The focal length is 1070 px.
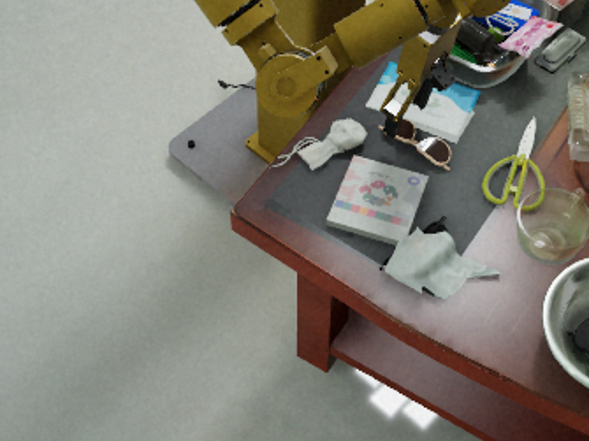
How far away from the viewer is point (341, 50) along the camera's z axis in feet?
4.52

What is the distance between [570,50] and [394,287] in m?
0.57

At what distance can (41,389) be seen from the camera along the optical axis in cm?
206.2

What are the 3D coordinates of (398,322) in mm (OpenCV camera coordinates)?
(148, 145, 1526)

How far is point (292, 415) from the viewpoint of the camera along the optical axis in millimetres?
2030

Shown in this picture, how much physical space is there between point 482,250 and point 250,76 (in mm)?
1078

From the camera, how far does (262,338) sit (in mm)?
2126

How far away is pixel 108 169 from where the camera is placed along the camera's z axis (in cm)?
236.7

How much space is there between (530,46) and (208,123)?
0.90 metres

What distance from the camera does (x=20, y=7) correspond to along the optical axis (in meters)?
2.65

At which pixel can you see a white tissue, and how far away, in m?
[440,273], 1.563 m

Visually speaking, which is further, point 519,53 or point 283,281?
point 283,281

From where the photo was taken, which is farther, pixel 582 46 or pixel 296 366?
pixel 296 366

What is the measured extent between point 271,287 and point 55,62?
80.9cm

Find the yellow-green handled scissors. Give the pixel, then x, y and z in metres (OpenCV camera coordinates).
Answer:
(528, 137), at (0.374, -0.132, 1.710)

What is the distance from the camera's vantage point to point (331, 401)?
2.05 m

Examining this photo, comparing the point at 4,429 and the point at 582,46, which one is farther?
the point at 4,429

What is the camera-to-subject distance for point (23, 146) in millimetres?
2403

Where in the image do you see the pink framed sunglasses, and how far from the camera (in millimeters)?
(429, 150), 1685 millimeters

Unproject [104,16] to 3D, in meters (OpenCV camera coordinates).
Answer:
(-0.463, -0.498, 2.638)
